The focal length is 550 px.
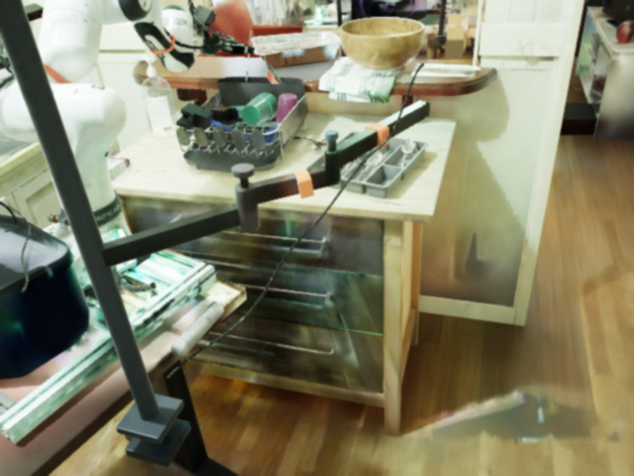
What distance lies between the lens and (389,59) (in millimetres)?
1738

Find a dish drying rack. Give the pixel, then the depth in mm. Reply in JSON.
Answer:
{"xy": [208, 155], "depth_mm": 1723}

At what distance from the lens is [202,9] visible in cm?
170.3

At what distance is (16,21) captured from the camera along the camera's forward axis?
0.551 meters

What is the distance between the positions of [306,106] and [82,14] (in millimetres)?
854

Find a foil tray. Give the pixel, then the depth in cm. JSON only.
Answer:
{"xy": [271, 47], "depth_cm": 191.6}

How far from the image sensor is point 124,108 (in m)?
1.064

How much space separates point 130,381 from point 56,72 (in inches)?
24.80

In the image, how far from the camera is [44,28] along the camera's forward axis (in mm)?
1063

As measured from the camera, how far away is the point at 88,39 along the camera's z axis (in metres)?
1.080

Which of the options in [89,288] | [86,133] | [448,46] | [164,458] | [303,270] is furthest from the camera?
[448,46]

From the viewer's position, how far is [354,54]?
1.769m

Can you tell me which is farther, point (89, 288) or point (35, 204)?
point (35, 204)

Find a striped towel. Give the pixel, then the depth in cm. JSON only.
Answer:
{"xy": [351, 88], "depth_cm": 177.8}

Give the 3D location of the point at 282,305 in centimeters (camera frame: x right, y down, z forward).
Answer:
(-10.8, 21.4, 173.3)

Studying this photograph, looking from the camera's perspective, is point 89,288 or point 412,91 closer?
point 89,288

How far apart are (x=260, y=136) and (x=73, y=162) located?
3.034ft

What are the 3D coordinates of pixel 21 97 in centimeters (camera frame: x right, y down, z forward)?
(-55.4, -26.2, 102.7)

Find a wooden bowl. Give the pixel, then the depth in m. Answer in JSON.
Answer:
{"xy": [370, 46], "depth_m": 1.717}

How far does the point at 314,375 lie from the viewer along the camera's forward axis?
186.7 cm

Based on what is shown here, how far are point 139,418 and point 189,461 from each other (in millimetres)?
863
